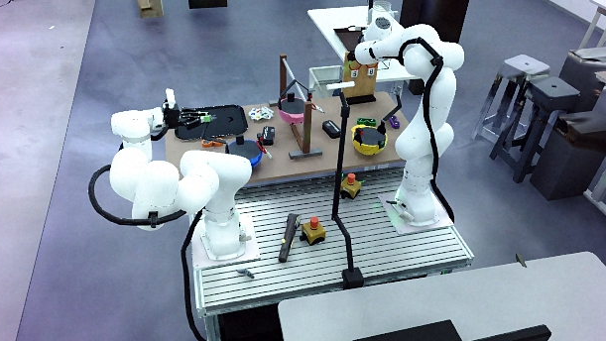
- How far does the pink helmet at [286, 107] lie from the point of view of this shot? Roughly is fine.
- 2.2 m
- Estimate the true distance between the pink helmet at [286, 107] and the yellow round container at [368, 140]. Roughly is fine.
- 0.4 m
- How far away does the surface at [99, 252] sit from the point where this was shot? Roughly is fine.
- 2.8 m
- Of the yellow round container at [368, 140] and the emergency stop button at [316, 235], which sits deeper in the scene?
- The yellow round container
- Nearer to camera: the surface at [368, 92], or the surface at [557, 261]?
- The surface at [557, 261]
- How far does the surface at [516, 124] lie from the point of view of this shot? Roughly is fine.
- 3.5 m
